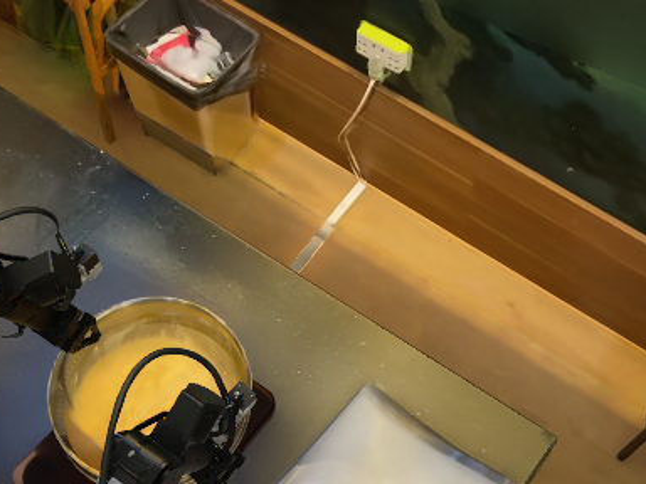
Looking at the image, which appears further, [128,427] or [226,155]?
[226,155]

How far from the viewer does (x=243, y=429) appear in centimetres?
191.6

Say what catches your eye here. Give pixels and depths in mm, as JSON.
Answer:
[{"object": "trash bin", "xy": [221, 125], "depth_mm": 3290}]

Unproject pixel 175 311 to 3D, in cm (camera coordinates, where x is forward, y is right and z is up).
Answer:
(202.0, -23.3, -11.1)

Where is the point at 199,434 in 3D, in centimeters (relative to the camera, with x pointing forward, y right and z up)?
(164.8, -16.0, -25.0)

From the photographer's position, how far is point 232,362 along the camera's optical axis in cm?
199.5

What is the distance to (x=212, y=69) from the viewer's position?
128.96 inches

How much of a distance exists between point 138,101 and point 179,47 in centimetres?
19.9

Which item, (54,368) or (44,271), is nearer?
(44,271)

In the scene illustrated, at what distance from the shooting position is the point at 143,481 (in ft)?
5.15

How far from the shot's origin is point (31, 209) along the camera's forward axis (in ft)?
5.80

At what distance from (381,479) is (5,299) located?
26.44 inches

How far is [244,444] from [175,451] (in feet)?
1.35

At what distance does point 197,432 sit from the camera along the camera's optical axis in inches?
64.82

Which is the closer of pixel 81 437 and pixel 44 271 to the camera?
pixel 44 271

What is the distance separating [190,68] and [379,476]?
1536 millimetres

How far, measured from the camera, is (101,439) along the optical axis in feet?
6.33

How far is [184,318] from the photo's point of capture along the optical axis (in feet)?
6.65
